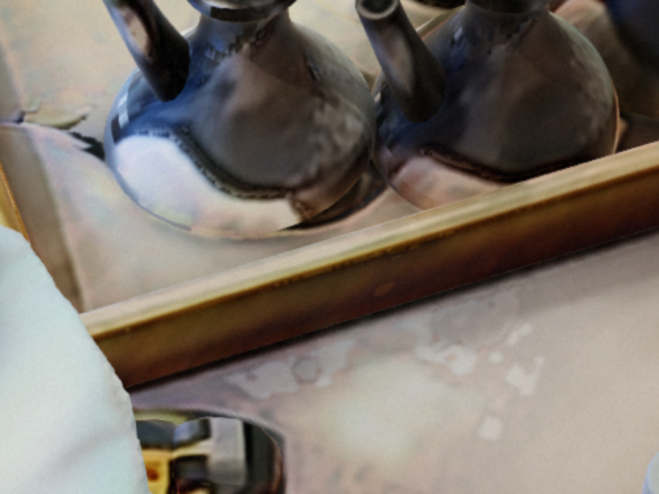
> Range to the spot at 391,262? Use cm. Just the number.
86
> Determine whether the spot at 147,350 is positioned at a distance of less than 50 cm from the camera.
No.
> What's the distance between the dark ceramic pot at pixel 244,131 and the spot at 391,262? Use cm. Just the number.
6
> In the actual world, the spot at 295,13 is how far from the spot at 367,239? Use cm. Just the number.
11
> Work out how far the dark ceramic pot at pixel 244,131 is from the camera's viewpoint. Use cm. Just the number.
87
> Quick one: depth of the spot at 289,134? Use cm. Just the number.
87
> The spot at 295,13 is how far from the camera? Use cm. Just the number.
94
> Give the depth of the spot at 386,74 relative to the camera. Use cm. Just the number.
86
